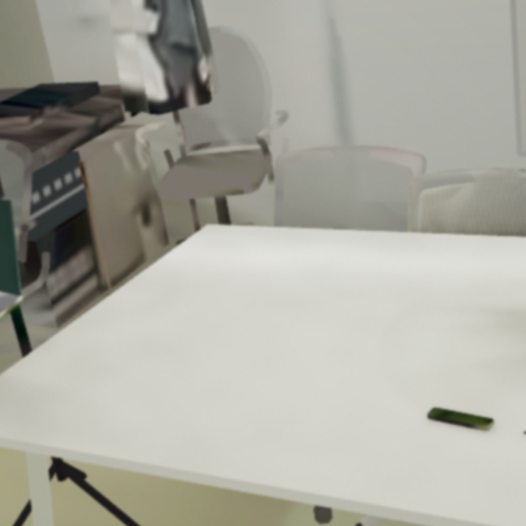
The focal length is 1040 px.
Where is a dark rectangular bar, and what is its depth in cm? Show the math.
Position in the image: (471, 423)
Edges: (429, 412), (493, 425)
Size in the image = sqrt((493 - 429)^2 + (425 - 412)^2) = 65 px
True size ≈ 12.8 cm
Depth = focal length * true size / size in the image = 1040 * 12.8 / 65 = 204.8 cm
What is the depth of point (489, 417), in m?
1.978
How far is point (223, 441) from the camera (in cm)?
205.0
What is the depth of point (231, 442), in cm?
204.1
